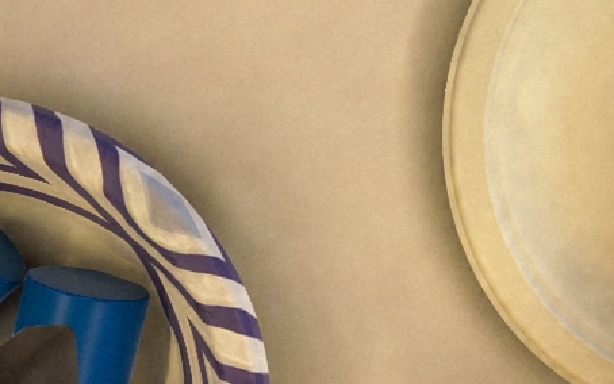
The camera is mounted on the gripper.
Prompt: How far back from the lens is pixel (x=272, y=352)?
Response: 262 millimetres

Prompt: Depth reading at pixel (x=200, y=160)?
Response: 258 millimetres

Prompt: What's the depth of pixel (x=568, y=235) in this frame?
Response: 252 millimetres

Prompt: Work out how far pixel (x=306, y=253) is from the camera's viewpoint.
Response: 259 millimetres

Prompt: Estimate the distance that separates pixel (x=572, y=93) and pixel (x=200, y=160).
Response: 98 millimetres

Prompt: distance from camera to pixel (x=398, y=319)?
Response: 259 millimetres

Prompt: How far away does pixel (x=261, y=253) sit from the point where this was shot?
Response: 259 millimetres

